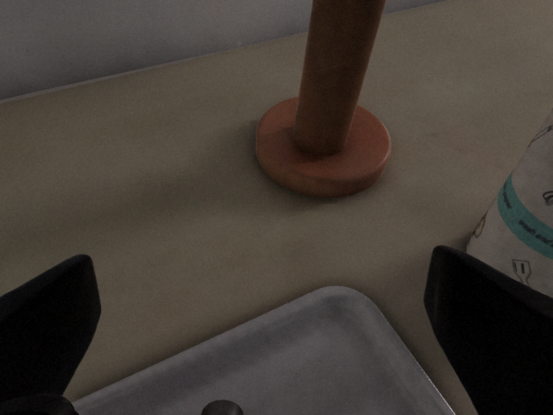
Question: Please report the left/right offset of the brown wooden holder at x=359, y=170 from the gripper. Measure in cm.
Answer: Roughly 8.6 centimetres to the right for the brown wooden holder at x=359, y=170.

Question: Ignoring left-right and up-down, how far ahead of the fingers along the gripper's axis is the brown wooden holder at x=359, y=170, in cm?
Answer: I'd say 22.9 centimetres.

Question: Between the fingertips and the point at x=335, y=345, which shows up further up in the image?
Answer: The fingertips are further up in the image.

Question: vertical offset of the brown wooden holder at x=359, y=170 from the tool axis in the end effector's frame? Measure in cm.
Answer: The TCP, moving up or down in the end effector's frame to center on the brown wooden holder at x=359, y=170, needs to go 3.9 centimetres down.

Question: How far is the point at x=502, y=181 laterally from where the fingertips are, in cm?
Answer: 22.9 centimetres to the right or so.

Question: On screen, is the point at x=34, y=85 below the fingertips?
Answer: No.

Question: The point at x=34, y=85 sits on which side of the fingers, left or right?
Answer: Left.

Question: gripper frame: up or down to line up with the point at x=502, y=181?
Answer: For pointing at the point at x=502, y=181, the required vertical shift in gripper coordinates is down.

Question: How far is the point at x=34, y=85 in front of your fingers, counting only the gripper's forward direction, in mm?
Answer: It's 348 millimetres.

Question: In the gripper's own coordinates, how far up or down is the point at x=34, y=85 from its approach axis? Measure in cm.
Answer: For the arm to point straight at the point at x=34, y=85, its up/down shift in gripper coordinates is 2.1 centimetres up.

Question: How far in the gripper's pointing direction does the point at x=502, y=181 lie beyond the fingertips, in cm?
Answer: That'd be 25.1 centimetres.

